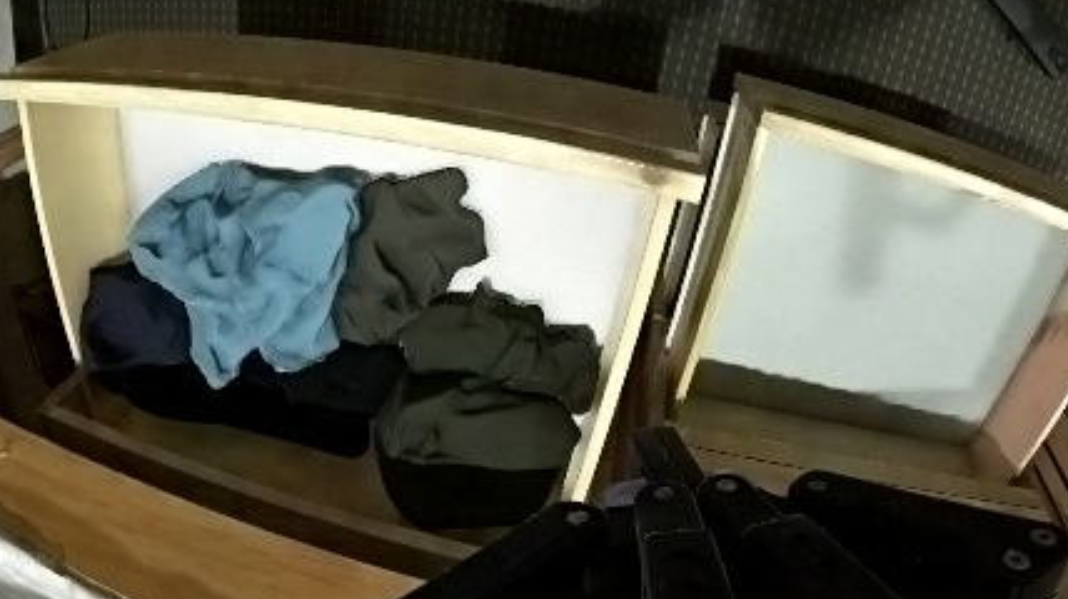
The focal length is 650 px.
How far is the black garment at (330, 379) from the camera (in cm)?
68.8
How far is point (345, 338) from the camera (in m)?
0.630
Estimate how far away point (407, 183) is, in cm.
57.4
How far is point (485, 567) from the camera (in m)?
0.103
